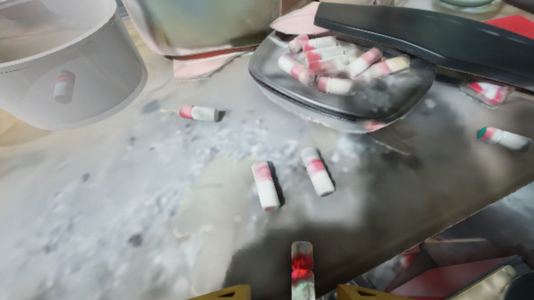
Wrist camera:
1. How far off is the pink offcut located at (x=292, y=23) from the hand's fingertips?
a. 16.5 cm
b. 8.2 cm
a.
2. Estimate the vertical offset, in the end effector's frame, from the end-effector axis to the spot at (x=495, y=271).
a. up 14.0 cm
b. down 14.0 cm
b.
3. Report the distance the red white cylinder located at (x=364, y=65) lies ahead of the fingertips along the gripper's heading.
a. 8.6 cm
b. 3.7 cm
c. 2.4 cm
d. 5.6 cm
d.
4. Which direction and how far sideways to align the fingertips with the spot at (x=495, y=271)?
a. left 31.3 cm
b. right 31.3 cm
b.
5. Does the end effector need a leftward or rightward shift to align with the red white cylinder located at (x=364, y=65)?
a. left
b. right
b.
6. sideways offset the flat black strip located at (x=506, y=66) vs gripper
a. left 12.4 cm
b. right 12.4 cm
b.
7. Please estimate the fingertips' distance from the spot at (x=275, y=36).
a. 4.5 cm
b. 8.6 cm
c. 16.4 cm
c.
